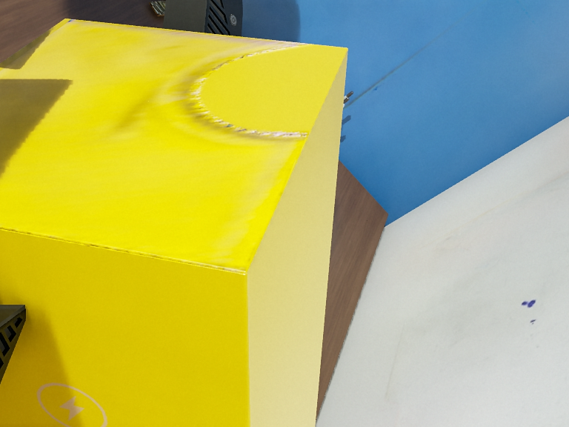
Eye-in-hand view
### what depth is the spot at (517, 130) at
71.6 cm

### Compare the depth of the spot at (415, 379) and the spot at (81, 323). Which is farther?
the spot at (415, 379)

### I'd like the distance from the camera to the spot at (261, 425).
20.2 cm

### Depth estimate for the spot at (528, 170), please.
65.7 cm

